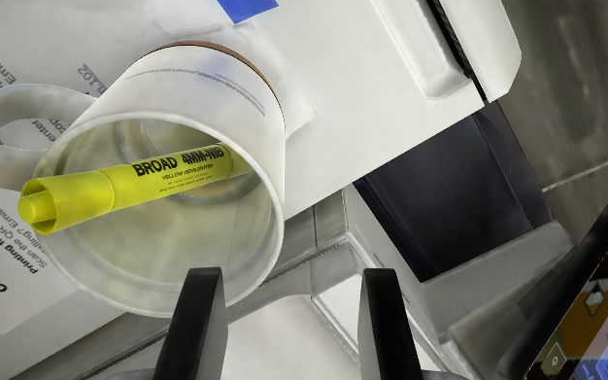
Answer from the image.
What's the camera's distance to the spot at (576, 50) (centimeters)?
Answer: 126.0
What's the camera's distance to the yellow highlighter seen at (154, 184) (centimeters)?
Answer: 18.9
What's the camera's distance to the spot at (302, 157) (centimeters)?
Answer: 28.7
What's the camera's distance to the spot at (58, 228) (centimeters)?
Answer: 15.6
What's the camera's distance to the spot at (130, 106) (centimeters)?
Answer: 15.4
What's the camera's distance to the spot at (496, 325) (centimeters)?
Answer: 38.1
